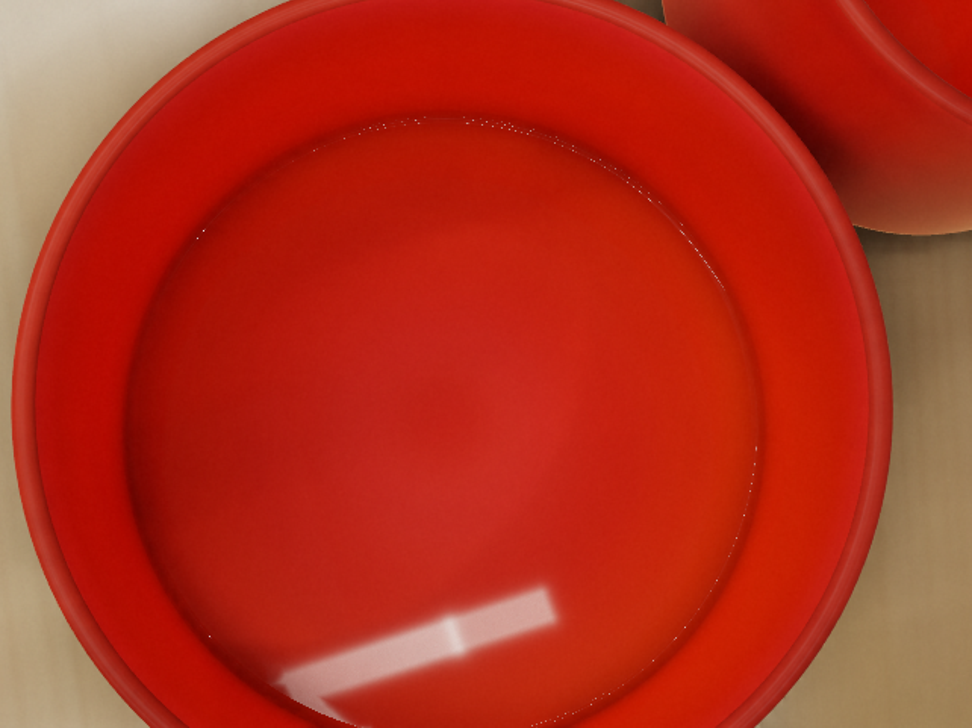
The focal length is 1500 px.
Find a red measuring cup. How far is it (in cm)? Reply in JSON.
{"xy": [542, 432], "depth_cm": 15.6}
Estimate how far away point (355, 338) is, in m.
0.16
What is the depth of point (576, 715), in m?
0.15
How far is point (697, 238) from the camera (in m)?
0.16
